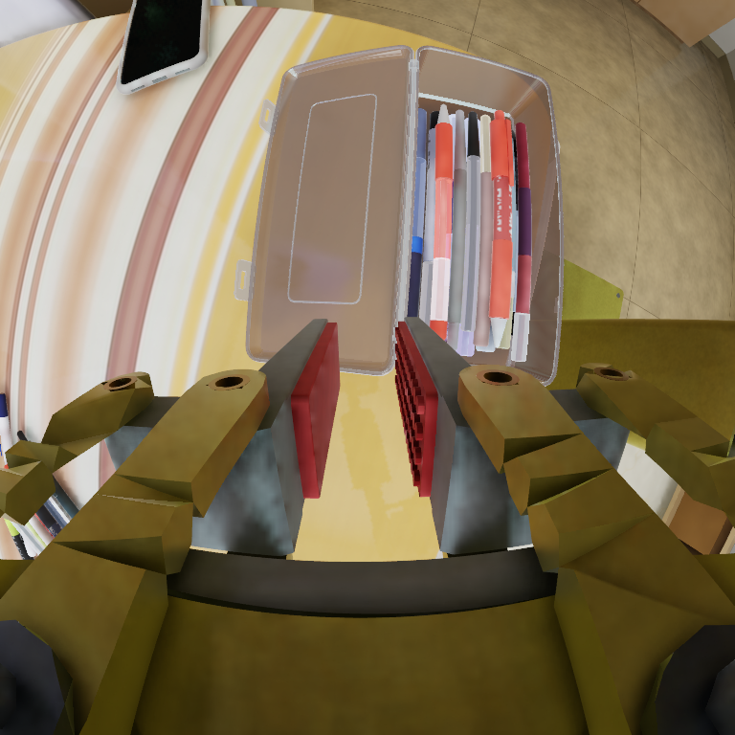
As far as I can tell, the grey pen at (460,218) is 7.1 in from the camera.
From the lens, the pinkish beige pen at (483,327) is about 7.3 in away.
The red click pen at (500,144) appears at a camera distance of 6.6 in.
The scene depth at the black phone at (148,51) is 6.1 in.
